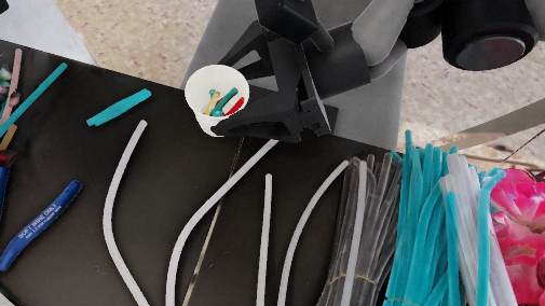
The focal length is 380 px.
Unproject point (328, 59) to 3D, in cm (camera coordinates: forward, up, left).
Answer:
(31.3, 7.6, -4.6)

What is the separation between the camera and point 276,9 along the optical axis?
0.24 m

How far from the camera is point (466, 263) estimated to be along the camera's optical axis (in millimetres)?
261

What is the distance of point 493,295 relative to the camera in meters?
0.25

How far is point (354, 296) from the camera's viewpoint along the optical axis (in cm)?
30.9

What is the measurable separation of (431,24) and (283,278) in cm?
24.7

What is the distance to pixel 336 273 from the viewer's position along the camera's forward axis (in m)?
0.32

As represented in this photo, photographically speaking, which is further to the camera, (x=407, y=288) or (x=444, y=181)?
(x=444, y=181)

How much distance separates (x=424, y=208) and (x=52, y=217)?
322 millimetres

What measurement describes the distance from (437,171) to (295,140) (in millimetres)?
124

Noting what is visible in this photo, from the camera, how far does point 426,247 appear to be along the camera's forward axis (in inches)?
11.47

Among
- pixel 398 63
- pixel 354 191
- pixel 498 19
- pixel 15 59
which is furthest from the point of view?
pixel 398 63

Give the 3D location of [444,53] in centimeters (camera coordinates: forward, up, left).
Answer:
(31.2, 8.1, -13.8)

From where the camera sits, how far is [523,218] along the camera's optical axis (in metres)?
0.29

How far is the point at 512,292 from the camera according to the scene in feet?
0.82

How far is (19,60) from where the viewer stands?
41.5 cm

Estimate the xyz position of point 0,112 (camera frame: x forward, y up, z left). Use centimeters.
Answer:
(38.4, 4.2, 27.9)

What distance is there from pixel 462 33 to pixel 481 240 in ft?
0.49

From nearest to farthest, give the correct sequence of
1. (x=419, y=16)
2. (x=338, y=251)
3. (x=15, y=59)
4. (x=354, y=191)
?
(x=419, y=16), (x=338, y=251), (x=354, y=191), (x=15, y=59)

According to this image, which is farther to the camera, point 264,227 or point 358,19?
point 264,227

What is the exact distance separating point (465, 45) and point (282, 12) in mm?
148

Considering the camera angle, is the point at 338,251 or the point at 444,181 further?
the point at 338,251

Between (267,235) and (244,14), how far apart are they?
66.1cm
